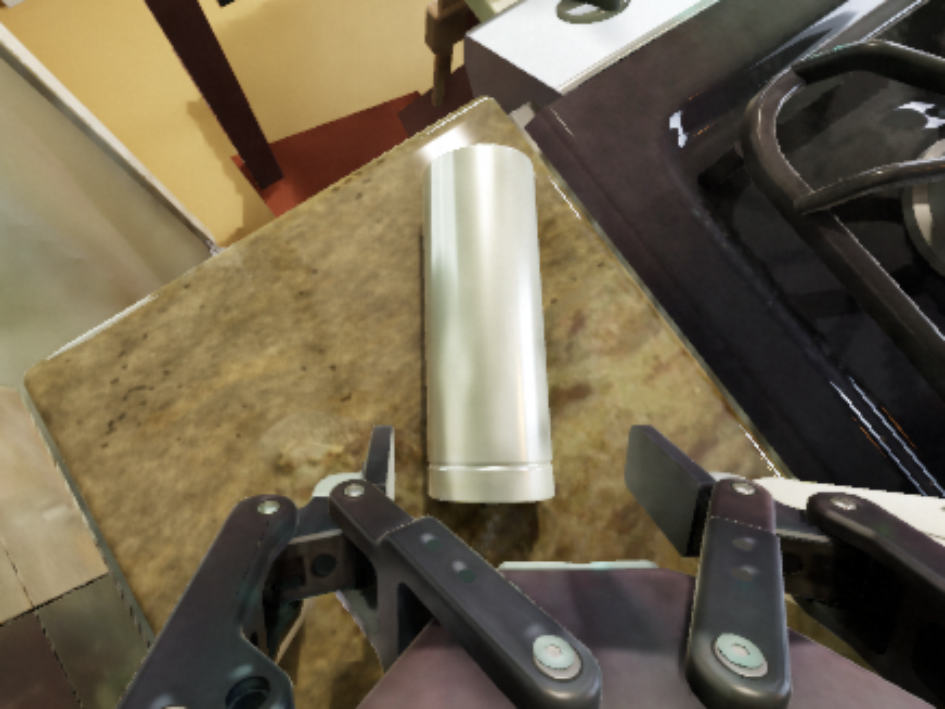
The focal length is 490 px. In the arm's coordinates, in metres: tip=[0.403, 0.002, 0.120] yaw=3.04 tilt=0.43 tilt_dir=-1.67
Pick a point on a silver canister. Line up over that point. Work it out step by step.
Silver canister: at (503, 465)
Spot straight below the gripper: (493, 439)
Offset right in the picture ≈ 0.004 m
Offset up in the picture ≈ -0.010 m
Picture right, in the arm's axes = (cos(yaw), sin(yaw)) = (cos(3.04), sin(3.04)) = (-0.995, 0.101)
Picture up, in the arm's axes = (-sin(yaw), cos(yaw)) = (-0.101, -0.995)
Move = offset right × picture right + offset up × picture up = 0.004 × (-0.995, 0.101) + (-0.010) × (-0.101, -0.995) = (-0.003, 0.010) m
New position = tip + move = (0.403, 0.002) + (-0.003, 0.010) = (0.400, 0.012) m
Length of the move = √((-0.003)² + 0.010²) = 0.010 m
Lined up before the move (within 0.02 m)? 0.010 < 0.02, so yes
